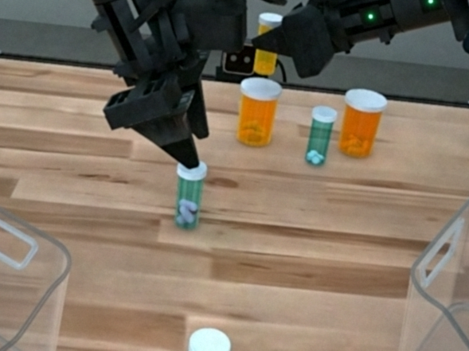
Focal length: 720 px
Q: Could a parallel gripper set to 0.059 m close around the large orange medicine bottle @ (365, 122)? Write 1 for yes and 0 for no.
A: 1
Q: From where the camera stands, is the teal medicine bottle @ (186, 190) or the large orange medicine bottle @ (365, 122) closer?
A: the teal medicine bottle
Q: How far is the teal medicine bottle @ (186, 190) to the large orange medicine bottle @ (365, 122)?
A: 0.25 m
